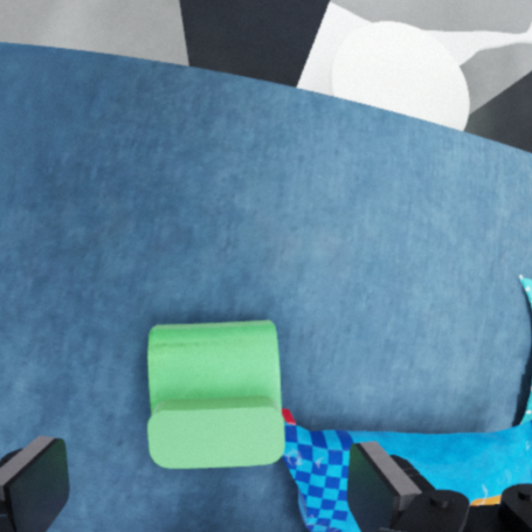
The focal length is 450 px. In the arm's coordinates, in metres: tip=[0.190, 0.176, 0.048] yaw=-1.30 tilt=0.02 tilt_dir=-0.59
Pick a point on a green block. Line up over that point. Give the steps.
Green block: pixel (235, 378)
Spot straight below the gripper: (211, 409)
Gap right in the picture ≈ 0.011 m
Gap up in the picture ≈ 0.010 m
Picture right, in the arm's axes = (cos(yaw), sin(yaw)) = (cos(-1.30), sin(-1.30)) = (0.267, -0.964)
Picture up, in the arm's axes = (-sin(yaw), cos(yaw)) = (0.964, 0.267)
Move = gap right × picture right + gap up × picture up = 0.011 × (0.267, -0.964) + 0.010 × (0.964, 0.267) = (0.013, -0.008) m
Goal = tip + move = (0.190, 0.176) + (0.013, -0.008) = (0.203, 0.168) m
Length of the move = √(0.013² + (-0.008)²) = 0.015 m
Already lined up (within 0.02 m)? 0.015 < 0.02, so yes
